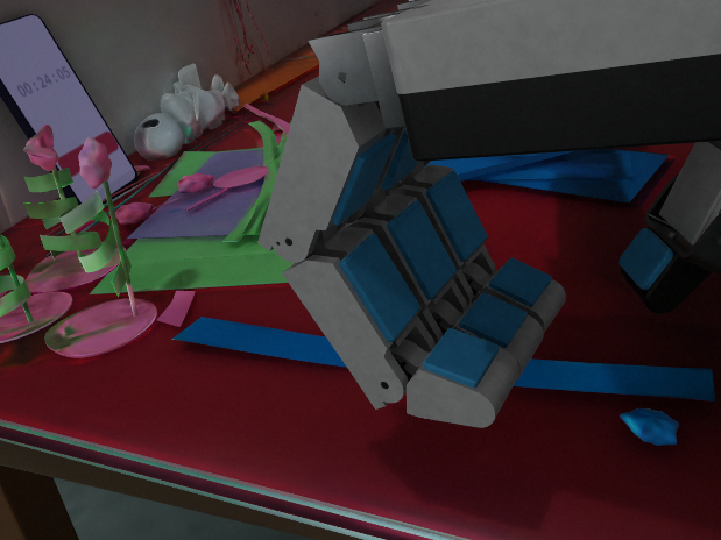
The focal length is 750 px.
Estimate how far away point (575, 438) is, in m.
0.306
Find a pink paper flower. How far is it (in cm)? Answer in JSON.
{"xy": [114, 329], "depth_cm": 43.1}
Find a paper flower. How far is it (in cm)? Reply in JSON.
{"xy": [13, 322], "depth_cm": 45.6}
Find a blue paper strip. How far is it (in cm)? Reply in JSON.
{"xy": [588, 377], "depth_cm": 33.0}
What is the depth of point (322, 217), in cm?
23.2
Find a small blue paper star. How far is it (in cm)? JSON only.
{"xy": [641, 421], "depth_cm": 29.6}
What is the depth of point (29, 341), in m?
0.438
